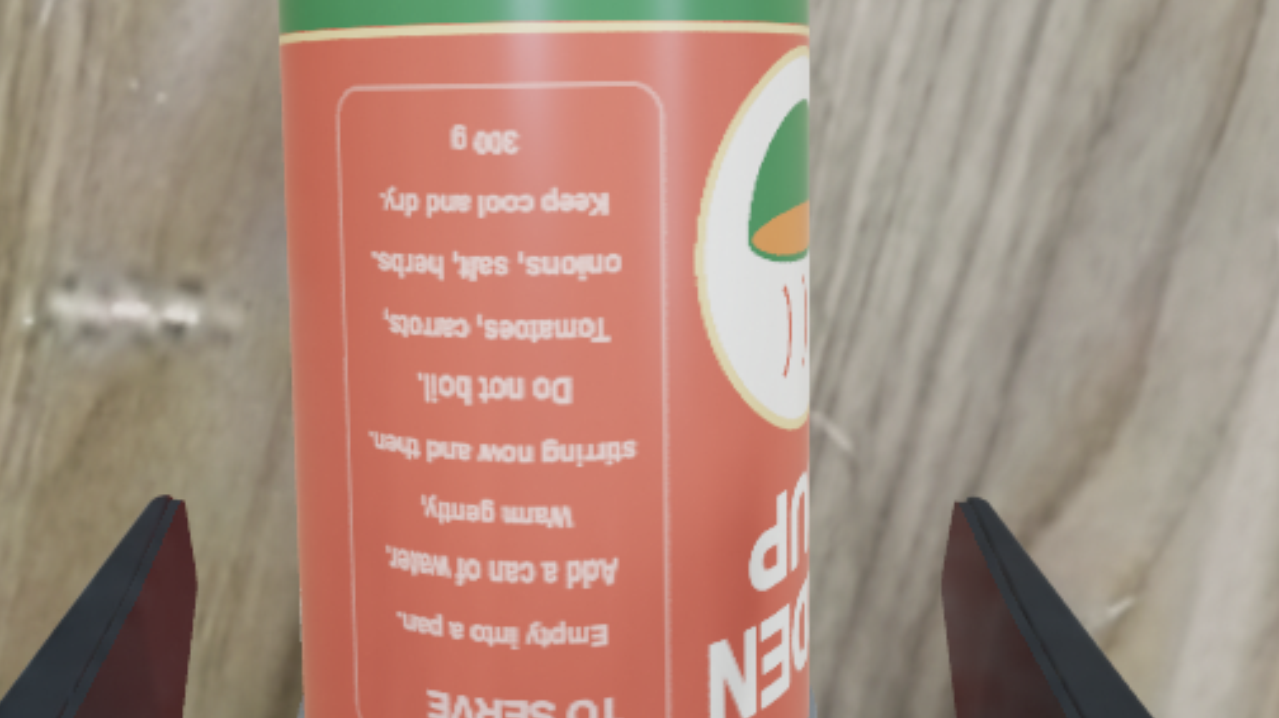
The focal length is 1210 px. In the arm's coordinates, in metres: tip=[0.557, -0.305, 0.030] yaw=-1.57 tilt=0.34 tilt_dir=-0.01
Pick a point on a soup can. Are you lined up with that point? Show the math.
Soup can: at (600, 176)
Where the gripper would land: (568, 525)
Error right in the image ≈ 0.003 m
Error up in the image ≈ 0.036 m
Image right, in the arm's axes = (cos(yaw), sin(yaw)) = (cos(-1.57), sin(-1.57)) = (0.001, -1.000)
Image up, in the arm's axes = (-sin(yaw), cos(yaw)) = (1.000, 0.001)
Move = error right * image right + error up * image up = 0.003 * (0.001, -1.000) + 0.036 * (1.000, 0.001) = (0.036, -0.003) m
Goal = tip + move = (0.557, -0.305) + (0.036, -0.003) = (0.593, -0.308) m
Length of the move = sqrt(0.036^2 + (-0.003)^2) = 0.036 m
Lined up (within 0.02 m)? 0.036 >= 0.02, so no
